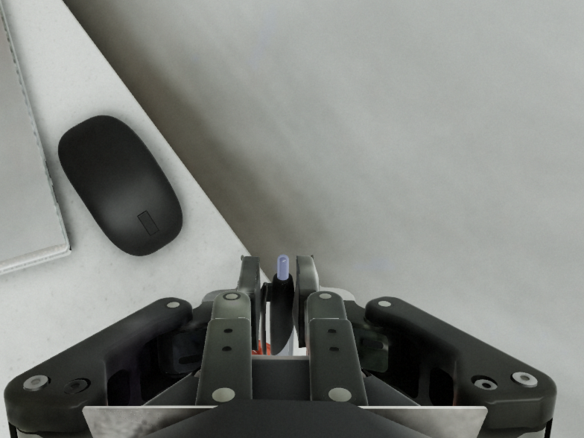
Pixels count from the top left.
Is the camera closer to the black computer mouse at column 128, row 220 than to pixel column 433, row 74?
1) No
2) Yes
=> 1
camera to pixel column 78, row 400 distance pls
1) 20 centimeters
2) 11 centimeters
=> 2
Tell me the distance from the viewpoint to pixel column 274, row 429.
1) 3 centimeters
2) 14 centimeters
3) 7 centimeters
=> 3
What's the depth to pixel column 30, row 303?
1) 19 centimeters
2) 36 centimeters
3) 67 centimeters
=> 2
